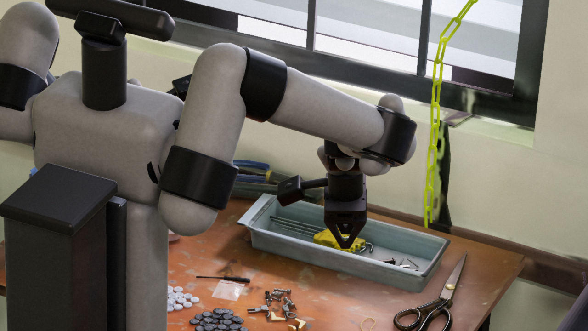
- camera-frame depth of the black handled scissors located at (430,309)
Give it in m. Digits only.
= 3.25
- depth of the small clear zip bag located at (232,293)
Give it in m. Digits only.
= 3.27
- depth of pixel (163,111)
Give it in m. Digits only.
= 2.71
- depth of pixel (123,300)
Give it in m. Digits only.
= 2.79
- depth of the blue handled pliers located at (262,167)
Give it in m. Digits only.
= 3.58
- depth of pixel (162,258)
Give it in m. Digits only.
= 2.82
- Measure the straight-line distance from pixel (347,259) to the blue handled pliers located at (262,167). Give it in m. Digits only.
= 0.33
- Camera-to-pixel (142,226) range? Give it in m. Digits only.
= 2.74
